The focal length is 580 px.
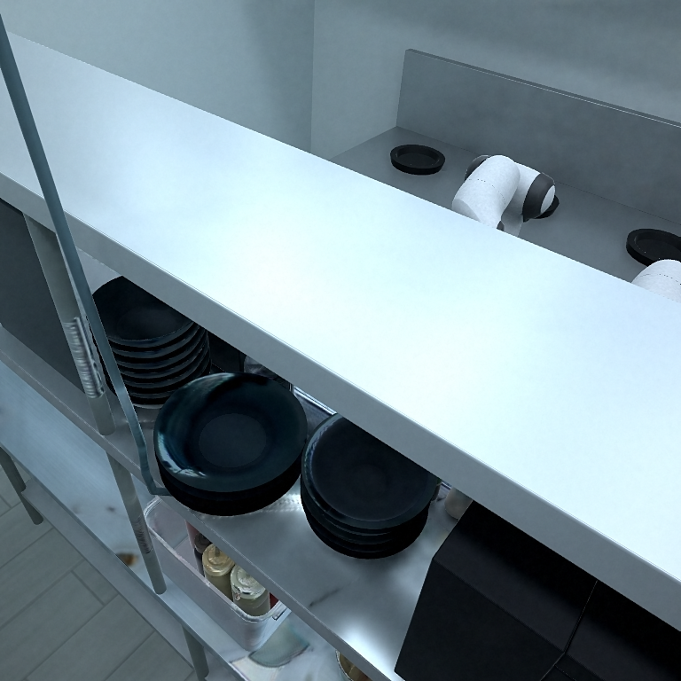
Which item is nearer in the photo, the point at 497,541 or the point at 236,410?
the point at 497,541

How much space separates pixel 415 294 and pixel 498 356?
91mm

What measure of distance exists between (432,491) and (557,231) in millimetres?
2101

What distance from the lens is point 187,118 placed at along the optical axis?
0.737m

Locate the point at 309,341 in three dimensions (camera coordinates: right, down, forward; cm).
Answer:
(-2.4, 0.1, 43.6)

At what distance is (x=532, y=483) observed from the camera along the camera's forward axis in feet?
1.157

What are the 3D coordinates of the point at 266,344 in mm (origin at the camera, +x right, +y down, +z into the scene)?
(-58, 3, 449)

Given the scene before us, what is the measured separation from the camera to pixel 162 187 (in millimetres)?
600

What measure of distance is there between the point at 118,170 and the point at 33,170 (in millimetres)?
87

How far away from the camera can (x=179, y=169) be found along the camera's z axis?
2.071 ft

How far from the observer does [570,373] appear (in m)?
0.427

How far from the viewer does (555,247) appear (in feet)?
7.865

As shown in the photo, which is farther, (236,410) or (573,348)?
(236,410)

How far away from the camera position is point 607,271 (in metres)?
2.287

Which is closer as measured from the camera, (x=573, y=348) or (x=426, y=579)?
(x=573, y=348)

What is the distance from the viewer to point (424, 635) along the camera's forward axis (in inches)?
21.52

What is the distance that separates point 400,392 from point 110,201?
0.364 meters
